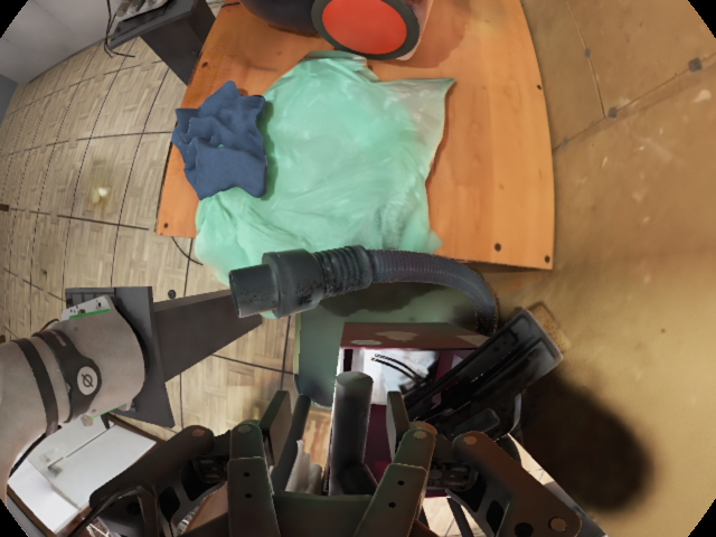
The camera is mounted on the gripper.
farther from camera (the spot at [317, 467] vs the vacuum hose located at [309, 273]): the spot at [317, 467]
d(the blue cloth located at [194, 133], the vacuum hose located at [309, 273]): 10.5in
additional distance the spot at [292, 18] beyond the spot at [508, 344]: 2.0in
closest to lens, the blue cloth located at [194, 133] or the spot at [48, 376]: the spot at [48, 376]
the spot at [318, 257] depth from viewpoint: 9.6in
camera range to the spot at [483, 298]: 14.8in
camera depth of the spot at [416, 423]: 4.3in
